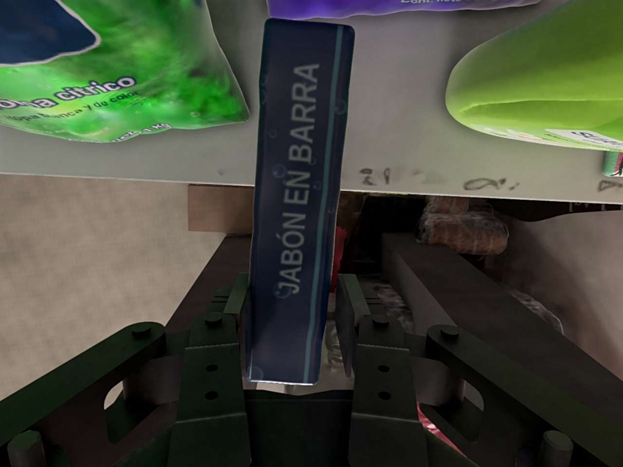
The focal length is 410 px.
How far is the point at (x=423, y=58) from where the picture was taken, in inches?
approx. 10.4 inches
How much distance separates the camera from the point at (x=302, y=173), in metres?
approx. 0.130 metres
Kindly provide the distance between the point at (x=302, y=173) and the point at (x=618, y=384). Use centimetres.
approx. 54.9 centimetres
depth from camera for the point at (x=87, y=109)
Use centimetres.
approx. 19.5 centimetres
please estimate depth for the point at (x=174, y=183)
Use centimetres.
approx. 121.9 centimetres
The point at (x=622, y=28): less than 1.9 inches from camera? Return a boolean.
false
